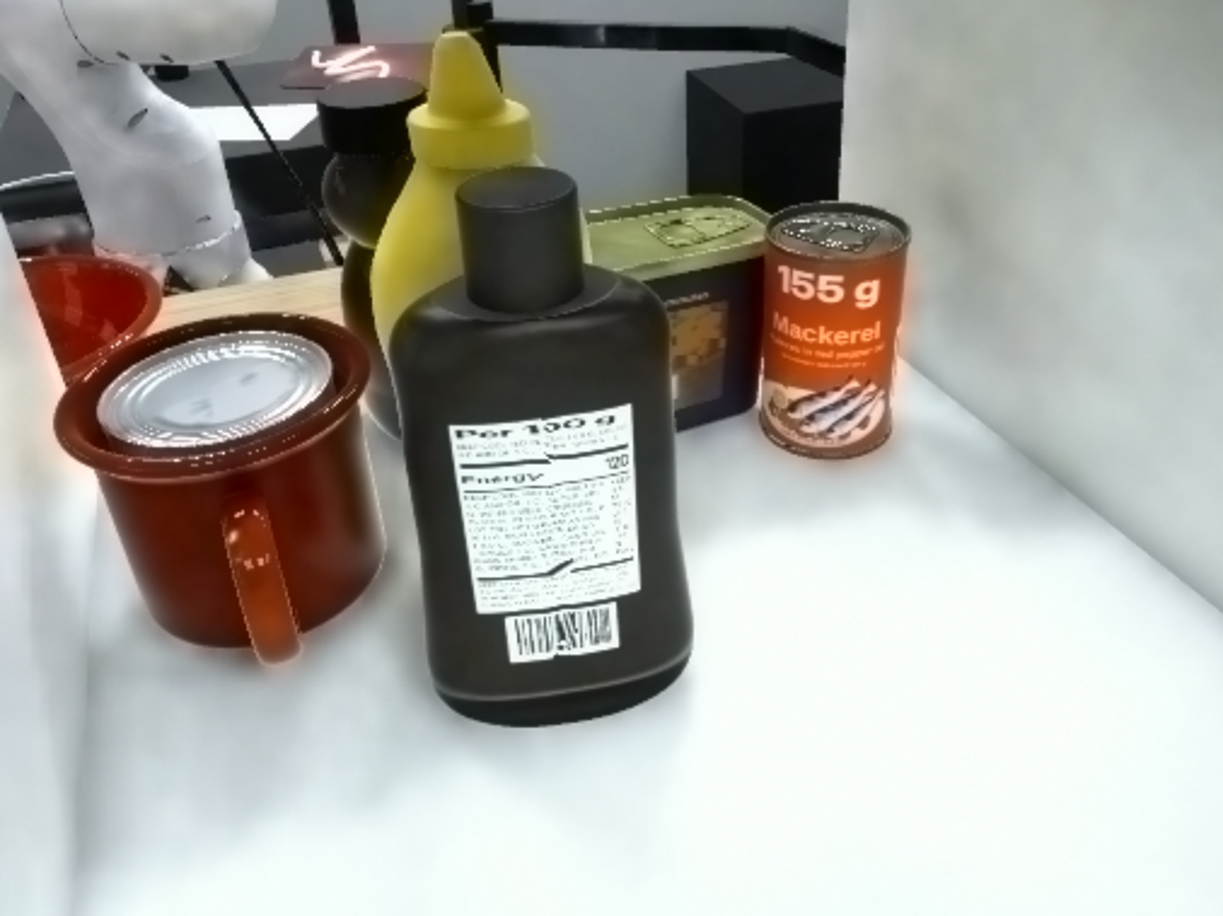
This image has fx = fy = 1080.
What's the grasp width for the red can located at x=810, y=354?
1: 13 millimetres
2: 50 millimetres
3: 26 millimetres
2
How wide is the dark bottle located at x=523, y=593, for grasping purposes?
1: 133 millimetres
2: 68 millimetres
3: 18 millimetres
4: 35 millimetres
2
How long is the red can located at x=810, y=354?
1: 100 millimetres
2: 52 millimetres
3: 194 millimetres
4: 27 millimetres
1
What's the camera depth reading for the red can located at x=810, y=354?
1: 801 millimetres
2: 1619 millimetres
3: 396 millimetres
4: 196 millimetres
3
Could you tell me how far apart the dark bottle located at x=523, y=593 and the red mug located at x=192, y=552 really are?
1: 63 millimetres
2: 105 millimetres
2
